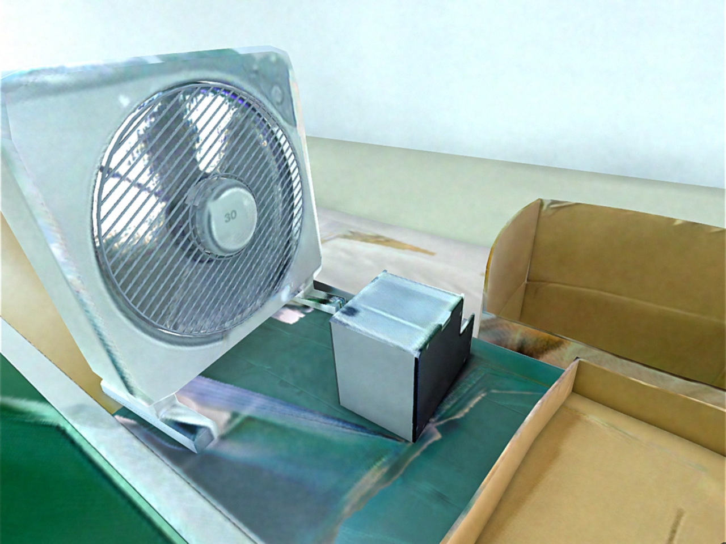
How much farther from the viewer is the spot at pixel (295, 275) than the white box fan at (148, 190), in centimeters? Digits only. 21
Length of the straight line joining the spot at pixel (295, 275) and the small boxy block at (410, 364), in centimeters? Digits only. 30
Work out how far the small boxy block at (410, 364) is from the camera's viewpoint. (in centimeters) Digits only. 42
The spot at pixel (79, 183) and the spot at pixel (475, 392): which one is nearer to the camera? spot at pixel (79, 183)
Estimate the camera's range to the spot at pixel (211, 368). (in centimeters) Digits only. 61
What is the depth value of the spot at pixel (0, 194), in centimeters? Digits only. 36
